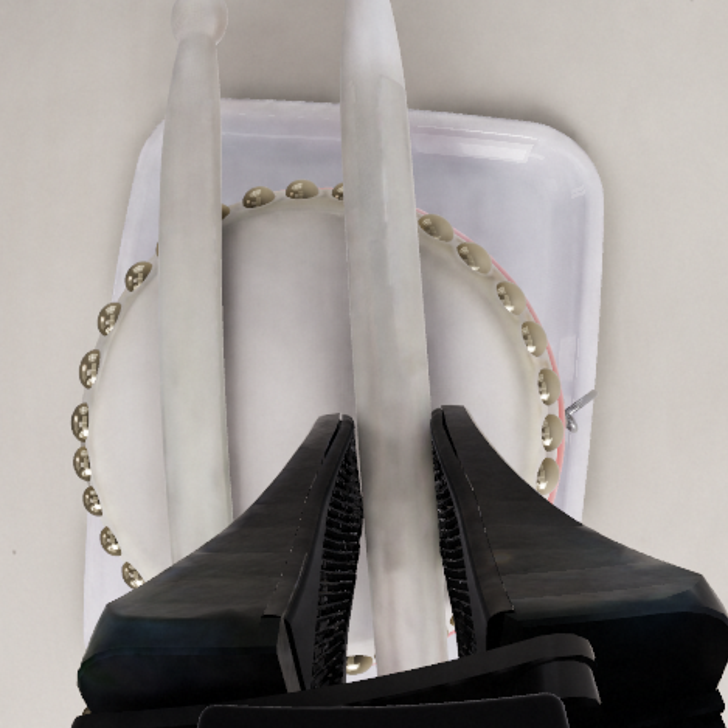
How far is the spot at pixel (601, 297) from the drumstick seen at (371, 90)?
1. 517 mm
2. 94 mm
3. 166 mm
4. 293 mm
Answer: 3.
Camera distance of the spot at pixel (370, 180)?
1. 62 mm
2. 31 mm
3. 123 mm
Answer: 3.
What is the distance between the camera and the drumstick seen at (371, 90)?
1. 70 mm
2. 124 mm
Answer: 2.
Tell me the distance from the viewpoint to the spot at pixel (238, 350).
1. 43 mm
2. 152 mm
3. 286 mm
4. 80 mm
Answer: 2.
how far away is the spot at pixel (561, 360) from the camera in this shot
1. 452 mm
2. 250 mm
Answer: 2.
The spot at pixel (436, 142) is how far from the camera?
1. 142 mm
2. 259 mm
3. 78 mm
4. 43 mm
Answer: 2.
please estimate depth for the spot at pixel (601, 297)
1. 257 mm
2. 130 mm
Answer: 1.
